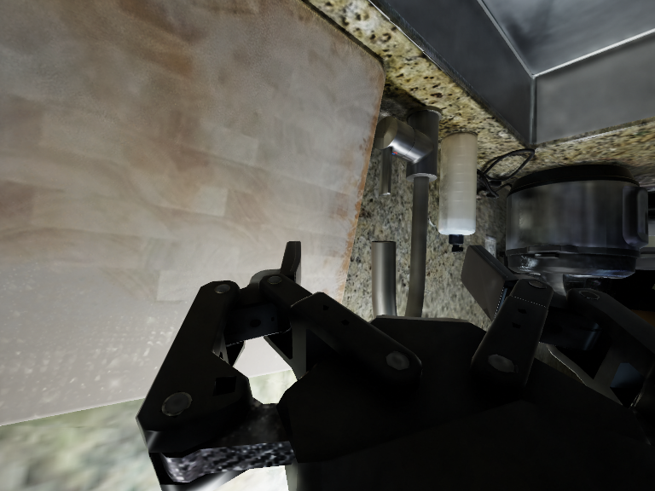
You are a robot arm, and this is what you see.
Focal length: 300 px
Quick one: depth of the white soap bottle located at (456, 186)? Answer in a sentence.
From where the picture was taken, the white soap bottle located at (456, 186) is about 513 millimetres away.
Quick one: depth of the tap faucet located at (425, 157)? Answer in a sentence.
From where the picture was taken, the tap faucet located at (425, 157) is about 448 millimetres away.
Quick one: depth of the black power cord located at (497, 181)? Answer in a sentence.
From where the picture was taken, the black power cord located at (497, 181) is about 734 millimetres away.
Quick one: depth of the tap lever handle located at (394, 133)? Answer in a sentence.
From where the picture was taken, the tap lever handle located at (394, 133) is about 402 millimetres away.
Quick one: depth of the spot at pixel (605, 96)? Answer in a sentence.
From where the picture was taken, the spot at pixel (605, 96) is about 503 millimetres away.
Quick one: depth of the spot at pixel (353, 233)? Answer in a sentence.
From where the picture was taken, the spot at pixel (353, 233) is about 374 millimetres away.
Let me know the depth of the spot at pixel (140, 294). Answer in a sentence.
Relative to the camera, the spot at pixel (140, 294) sits at a depth of 240 millimetres.
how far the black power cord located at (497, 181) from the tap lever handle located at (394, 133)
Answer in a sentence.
As the crow flies, the black power cord located at (497, 181) to the tap lever handle located at (394, 133) is 466 millimetres.
